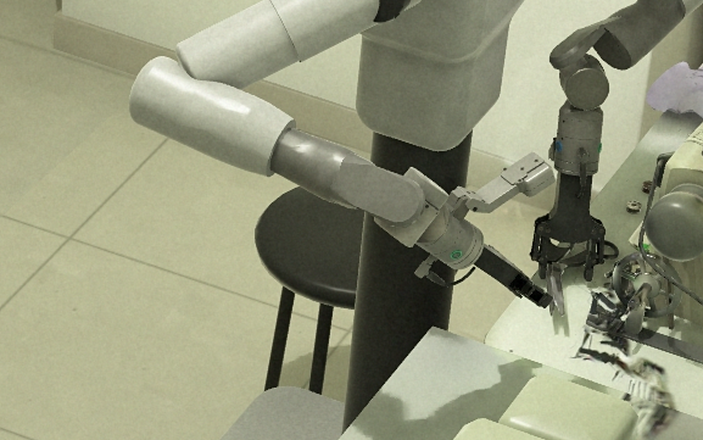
Pixel column 411, row 40 has a depth from the camera of 4.09 m.
The handwheel at column 687, row 228 has a depth from the camera of 4.09 m.
Pixel column 156, row 277 has a depth from the camera of 5.60 m.
Pixel column 239, row 148 has a depth from the camera of 3.86 m.
